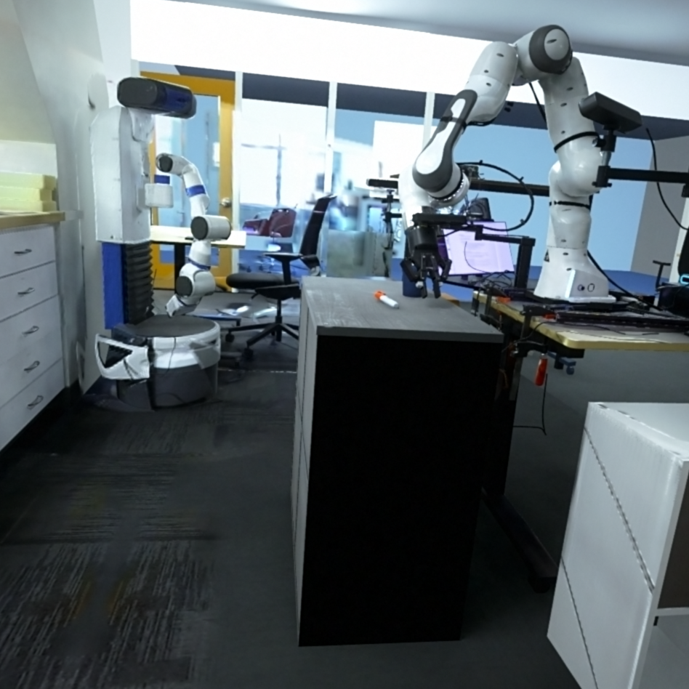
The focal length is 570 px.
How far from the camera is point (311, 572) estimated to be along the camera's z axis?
1270 mm

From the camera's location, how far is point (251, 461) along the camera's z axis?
2.239m

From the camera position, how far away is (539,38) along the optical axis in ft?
4.456

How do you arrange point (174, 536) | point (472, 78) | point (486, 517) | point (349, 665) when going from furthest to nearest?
point (486, 517)
point (174, 536)
point (472, 78)
point (349, 665)

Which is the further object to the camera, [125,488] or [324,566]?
[125,488]

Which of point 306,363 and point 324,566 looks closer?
point 324,566

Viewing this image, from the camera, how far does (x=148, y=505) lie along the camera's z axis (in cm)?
187.5

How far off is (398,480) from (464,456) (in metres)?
0.154

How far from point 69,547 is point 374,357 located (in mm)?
1110

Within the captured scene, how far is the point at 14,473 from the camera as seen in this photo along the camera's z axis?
202.7 centimetres

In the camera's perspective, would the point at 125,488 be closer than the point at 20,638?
No

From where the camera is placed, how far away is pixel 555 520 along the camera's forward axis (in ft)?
6.359

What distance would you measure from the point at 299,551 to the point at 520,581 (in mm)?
652

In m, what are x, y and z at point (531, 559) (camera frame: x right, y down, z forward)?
(0.526, 0.604, 1.590)

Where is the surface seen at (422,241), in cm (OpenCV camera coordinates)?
(19.5, -25.6, 142.4)

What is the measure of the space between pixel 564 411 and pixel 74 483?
2375 mm

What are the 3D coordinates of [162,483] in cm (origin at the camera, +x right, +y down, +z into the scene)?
(-64.2, 49.2, 202.1)

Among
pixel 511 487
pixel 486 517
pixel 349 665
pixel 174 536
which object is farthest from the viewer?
pixel 511 487

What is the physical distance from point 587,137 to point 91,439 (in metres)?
2.087

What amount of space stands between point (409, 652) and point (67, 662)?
2.472 ft

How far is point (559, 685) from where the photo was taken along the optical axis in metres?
1.248

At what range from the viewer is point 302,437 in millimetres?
1469

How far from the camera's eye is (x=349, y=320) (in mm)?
1201
